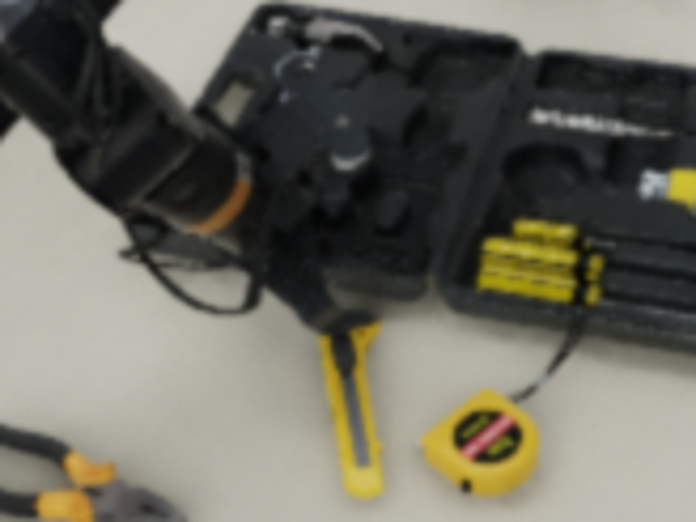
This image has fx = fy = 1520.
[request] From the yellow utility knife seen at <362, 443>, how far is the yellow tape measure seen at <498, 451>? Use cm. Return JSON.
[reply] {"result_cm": 8.3}
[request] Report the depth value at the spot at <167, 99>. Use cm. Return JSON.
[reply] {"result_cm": 76.8}
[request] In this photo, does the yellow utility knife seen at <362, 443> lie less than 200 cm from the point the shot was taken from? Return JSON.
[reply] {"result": true}
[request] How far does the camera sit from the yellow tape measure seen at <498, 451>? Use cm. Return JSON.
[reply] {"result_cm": 87.5}
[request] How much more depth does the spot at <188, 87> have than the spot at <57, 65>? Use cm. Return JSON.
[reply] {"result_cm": 43.5}
